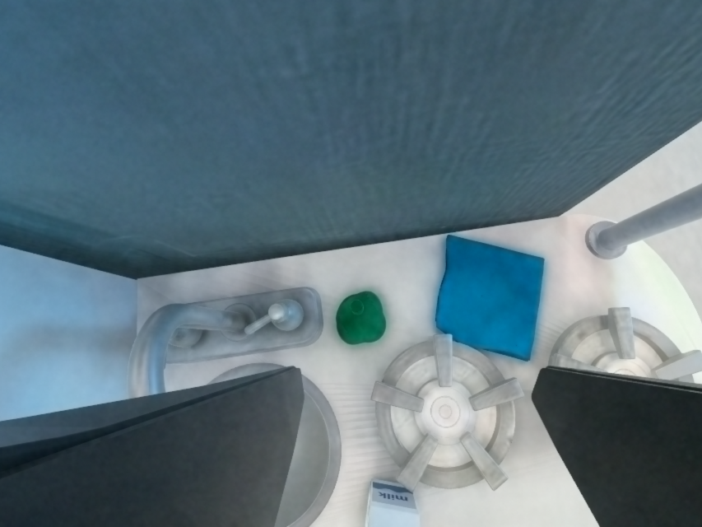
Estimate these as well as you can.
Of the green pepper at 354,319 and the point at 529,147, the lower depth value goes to the point at 529,147.
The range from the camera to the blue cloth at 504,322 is 32.3 centimeters.
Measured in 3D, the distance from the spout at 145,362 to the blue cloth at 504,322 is 29.5 centimeters.
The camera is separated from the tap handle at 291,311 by 30.7 centimeters.
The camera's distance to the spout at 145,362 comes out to 18.9 centimeters.
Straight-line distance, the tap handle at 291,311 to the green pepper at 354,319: 5.8 centimeters.
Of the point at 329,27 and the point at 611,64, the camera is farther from the point at 611,64.
